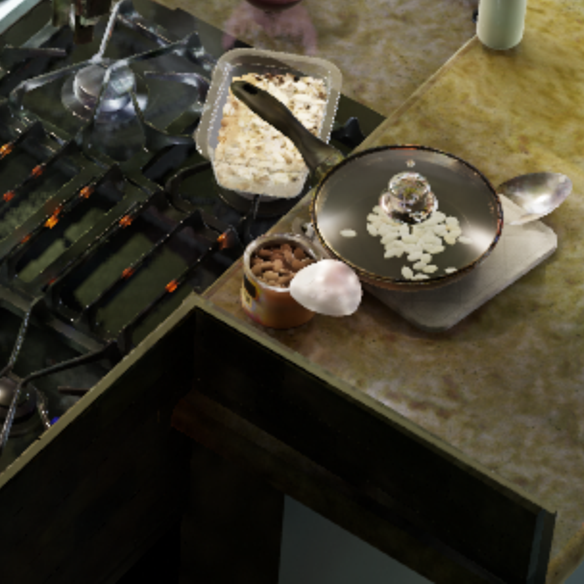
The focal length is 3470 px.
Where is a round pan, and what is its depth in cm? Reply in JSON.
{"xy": [412, 204], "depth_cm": 360.7}
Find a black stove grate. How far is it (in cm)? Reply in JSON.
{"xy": [108, 225], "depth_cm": 390.8}
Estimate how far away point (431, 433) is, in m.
3.338
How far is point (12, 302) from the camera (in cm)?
382.9
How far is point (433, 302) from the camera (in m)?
3.610
